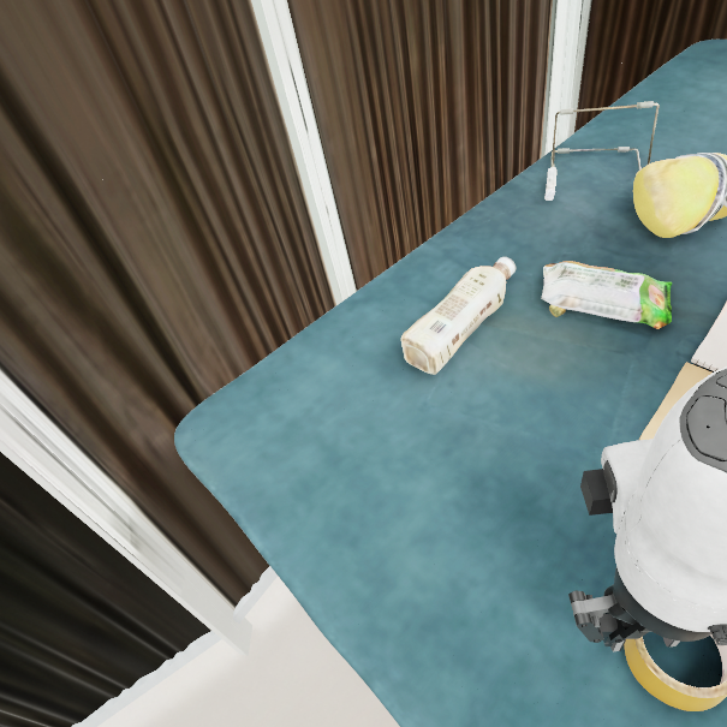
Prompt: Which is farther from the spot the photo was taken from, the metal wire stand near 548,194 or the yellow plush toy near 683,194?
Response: I'd go with the metal wire stand.

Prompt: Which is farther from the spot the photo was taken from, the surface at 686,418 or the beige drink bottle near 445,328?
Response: I'd go with the beige drink bottle near 445,328.

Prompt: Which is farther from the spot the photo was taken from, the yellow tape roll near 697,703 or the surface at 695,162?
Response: I'd go with the surface at 695,162.

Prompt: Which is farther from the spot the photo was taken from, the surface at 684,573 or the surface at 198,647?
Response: I'd go with the surface at 198,647.

